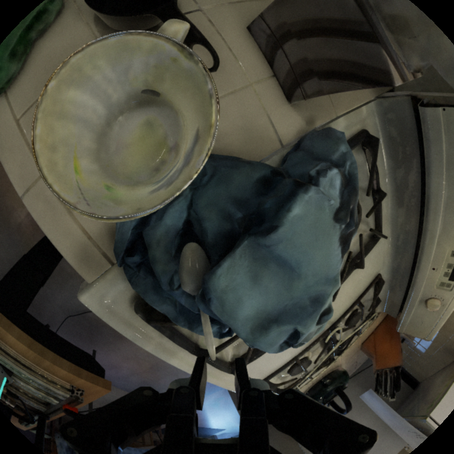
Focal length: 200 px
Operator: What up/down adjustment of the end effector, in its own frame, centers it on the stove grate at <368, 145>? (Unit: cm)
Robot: up: 25.1 cm
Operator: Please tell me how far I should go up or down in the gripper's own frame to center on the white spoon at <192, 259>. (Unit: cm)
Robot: up: 7.9 cm
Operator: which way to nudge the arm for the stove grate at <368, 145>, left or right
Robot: right
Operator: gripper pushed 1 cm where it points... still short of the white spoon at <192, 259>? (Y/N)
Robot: Y
